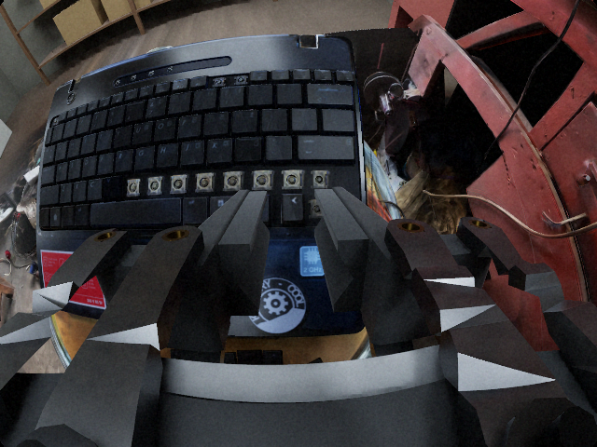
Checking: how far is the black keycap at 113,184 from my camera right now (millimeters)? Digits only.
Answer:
142
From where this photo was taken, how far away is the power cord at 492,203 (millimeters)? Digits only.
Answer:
303
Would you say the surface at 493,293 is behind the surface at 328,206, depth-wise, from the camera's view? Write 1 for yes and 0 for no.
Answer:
1
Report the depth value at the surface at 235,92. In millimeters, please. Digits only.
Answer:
145
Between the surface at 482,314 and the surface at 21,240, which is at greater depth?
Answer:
surface at 21,240
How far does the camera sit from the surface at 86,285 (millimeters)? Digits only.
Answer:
143
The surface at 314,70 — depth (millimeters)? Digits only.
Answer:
147
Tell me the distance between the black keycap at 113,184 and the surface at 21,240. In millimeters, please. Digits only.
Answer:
1371
